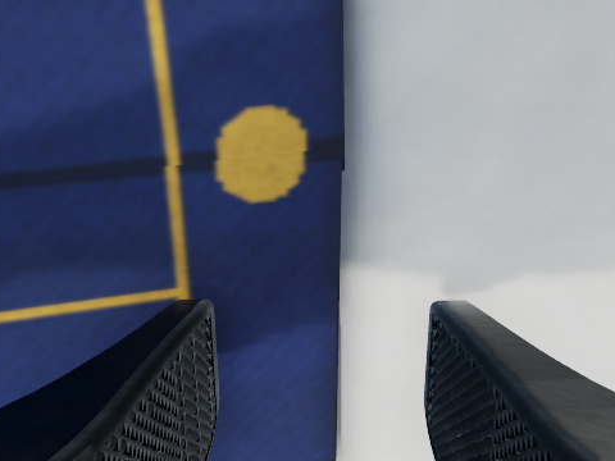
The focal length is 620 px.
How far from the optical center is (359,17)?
0.11m

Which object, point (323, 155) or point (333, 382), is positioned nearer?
point (323, 155)

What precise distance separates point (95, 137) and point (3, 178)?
1.5cm

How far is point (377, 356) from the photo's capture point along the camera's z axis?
0.449ft

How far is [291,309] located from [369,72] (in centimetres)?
4.7

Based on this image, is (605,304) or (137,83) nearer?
(137,83)

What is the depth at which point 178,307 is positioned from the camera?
0.10 metres

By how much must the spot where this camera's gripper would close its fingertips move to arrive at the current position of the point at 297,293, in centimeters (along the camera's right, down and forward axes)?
(-0.4, -0.7, 1.3)

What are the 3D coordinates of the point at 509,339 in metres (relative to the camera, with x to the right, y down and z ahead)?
(0.027, 0.015, 0.082)

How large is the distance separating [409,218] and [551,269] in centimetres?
3.7

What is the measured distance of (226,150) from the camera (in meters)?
0.10

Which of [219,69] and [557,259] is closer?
[219,69]

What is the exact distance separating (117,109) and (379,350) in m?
0.07

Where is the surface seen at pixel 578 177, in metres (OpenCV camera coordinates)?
(0.056, -0.011, 0.128)

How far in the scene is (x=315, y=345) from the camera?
0.414ft

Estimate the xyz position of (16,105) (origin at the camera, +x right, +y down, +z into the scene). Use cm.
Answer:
(-4.3, -1.9, 9.4)

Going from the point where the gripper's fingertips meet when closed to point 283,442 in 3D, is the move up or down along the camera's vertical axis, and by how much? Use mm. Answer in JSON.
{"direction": "down", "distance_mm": 26}

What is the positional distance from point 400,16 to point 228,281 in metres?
0.06

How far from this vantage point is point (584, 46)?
117mm

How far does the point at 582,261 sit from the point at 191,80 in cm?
9.3

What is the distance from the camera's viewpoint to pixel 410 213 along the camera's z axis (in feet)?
0.41

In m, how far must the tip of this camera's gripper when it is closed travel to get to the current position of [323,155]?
0.03

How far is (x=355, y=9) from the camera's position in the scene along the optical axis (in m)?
0.11

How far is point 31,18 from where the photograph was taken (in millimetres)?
90

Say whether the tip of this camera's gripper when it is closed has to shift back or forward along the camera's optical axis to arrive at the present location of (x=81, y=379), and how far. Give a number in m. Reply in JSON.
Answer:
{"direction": "back", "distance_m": 0.037}
